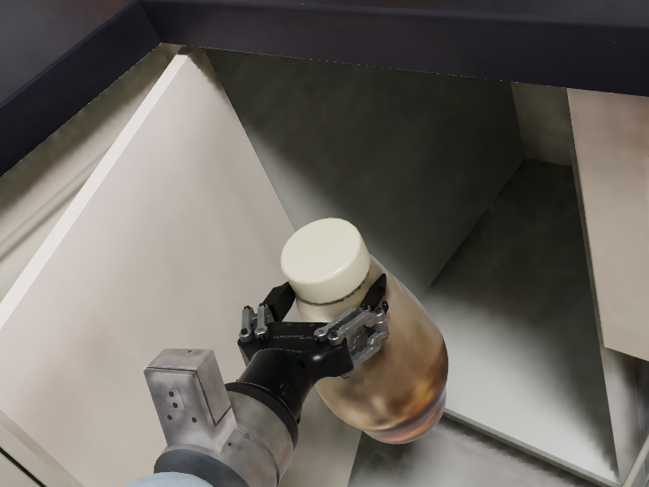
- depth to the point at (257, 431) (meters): 0.476
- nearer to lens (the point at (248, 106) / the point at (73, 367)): point at (73, 367)
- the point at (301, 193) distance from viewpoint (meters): 0.915
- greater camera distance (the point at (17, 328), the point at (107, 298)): point at (107, 298)
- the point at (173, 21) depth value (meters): 0.670
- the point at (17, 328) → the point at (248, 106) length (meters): 0.390
